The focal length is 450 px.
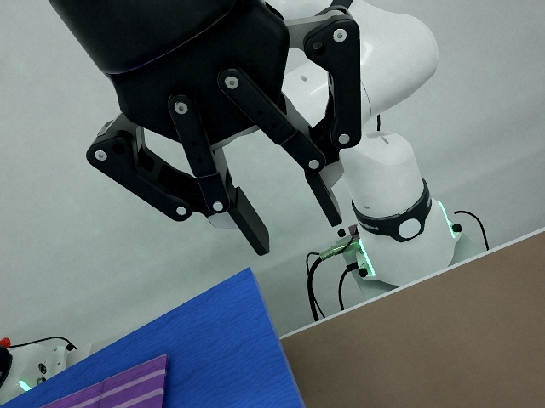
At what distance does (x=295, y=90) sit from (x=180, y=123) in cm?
38.3

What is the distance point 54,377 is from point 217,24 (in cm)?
59.2

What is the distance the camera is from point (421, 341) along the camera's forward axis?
1.743 ft

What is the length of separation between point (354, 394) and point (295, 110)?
1.316 ft

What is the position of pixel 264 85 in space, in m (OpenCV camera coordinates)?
(-0.004, -0.052, 0.198)

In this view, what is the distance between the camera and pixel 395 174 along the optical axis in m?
0.632

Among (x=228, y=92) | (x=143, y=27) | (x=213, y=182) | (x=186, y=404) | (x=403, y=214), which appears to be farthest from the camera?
(x=403, y=214)

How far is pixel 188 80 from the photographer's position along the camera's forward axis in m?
0.195

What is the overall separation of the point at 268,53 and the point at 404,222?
528 mm

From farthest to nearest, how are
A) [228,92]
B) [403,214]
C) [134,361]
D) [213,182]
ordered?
[403,214], [134,361], [213,182], [228,92]

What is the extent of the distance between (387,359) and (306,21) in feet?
1.465

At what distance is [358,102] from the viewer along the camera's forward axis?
20.1cm

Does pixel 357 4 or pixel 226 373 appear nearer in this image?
pixel 226 373

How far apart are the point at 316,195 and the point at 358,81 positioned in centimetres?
6.3

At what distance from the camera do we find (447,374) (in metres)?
0.488

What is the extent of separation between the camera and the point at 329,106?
0.226m

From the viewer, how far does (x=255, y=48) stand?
0.188 metres

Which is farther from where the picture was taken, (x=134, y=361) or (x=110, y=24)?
(x=134, y=361)

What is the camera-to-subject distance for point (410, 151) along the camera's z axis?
64.7 centimetres

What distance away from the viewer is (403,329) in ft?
1.819

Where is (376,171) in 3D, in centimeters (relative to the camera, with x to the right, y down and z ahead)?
(14.5, -4.5, 62.4)

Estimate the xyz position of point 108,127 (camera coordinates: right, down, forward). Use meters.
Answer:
(-0.078, -0.036, 0.216)

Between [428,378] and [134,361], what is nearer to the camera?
[428,378]
